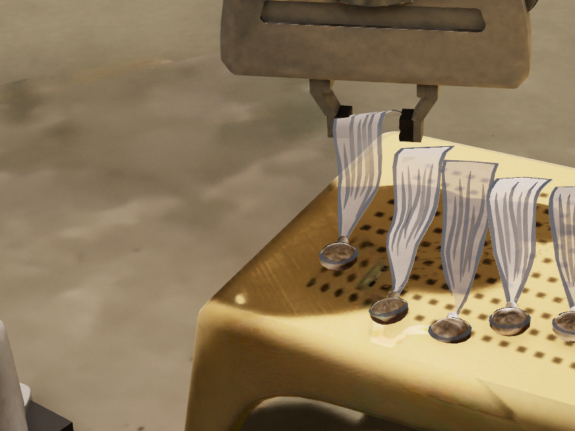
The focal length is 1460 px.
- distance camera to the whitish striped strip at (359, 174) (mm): 926
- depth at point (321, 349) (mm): 846
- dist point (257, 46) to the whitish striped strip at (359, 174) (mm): 108
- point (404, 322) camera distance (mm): 862
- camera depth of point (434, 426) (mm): 825
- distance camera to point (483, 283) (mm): 897
